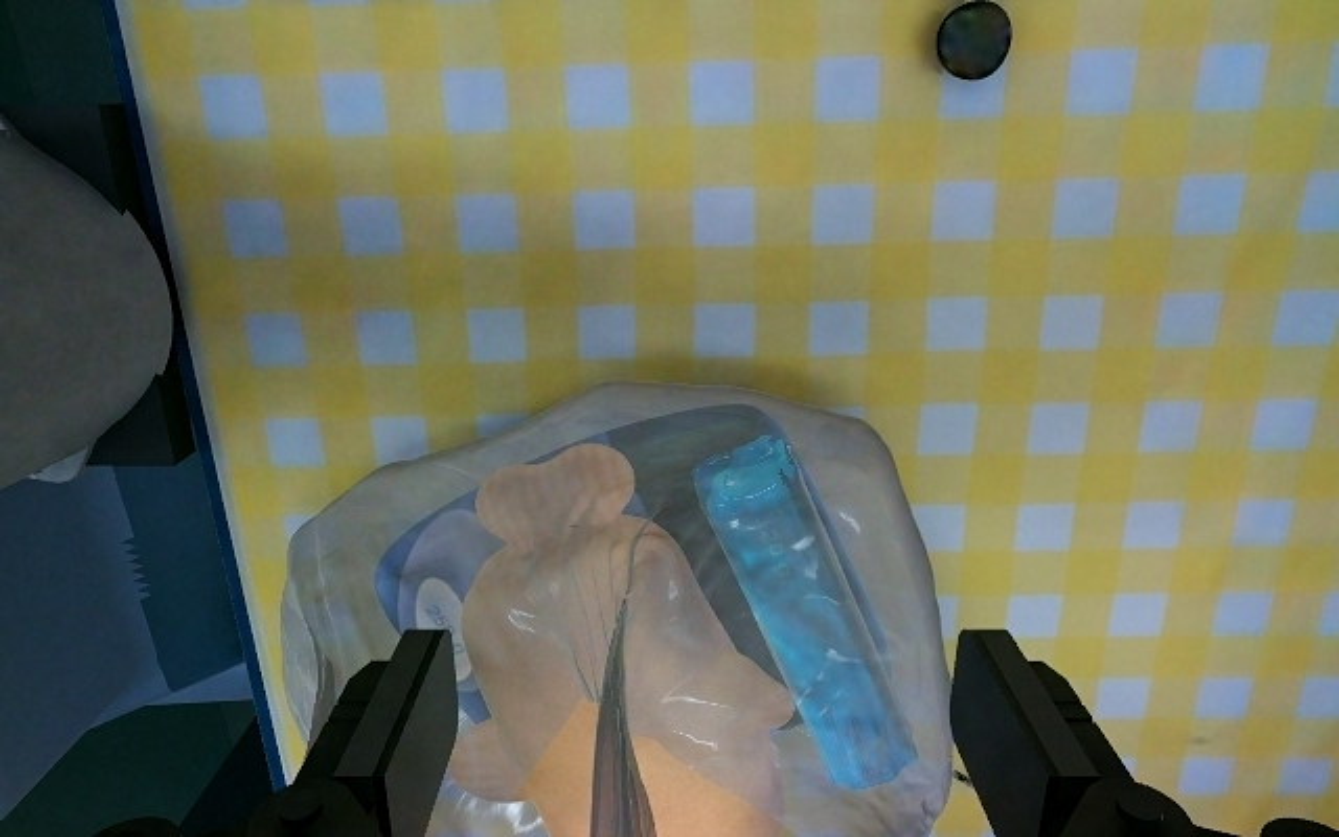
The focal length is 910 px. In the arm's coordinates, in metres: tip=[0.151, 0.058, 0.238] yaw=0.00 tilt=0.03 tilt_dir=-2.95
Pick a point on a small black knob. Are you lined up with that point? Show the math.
Small black knob: pixel (982, 53)
Going straight down, the gripper lands at: (699, 296)
Error right in the image ≈ 0.114 m
Error up in the image ≈ 0.106 m
Image right, in the arm's axes = (cos(yaw), sin(yaw)) = (cos(0.00), sin(0.00)) = (1.000, 0.000)
Image up, in the arm's axes = (-sin(yaw), cos(yaw)) = (0.000, 1.000)
Move = error right × image right + error up × image up = 0.114 × (1.000, 0.000) + 0.106 × (0.000, 1.000) = (0.114, 0.106) m
Goal = tip + move = (0.151, 0.058) + (0.114, 0.106) = (0.265, 0.164) m
Length of the move = √(0.114² + 0.106²) = 0.156 m
Lined up (within 0.02 m)? 0.156 ≥ 0.02, so no
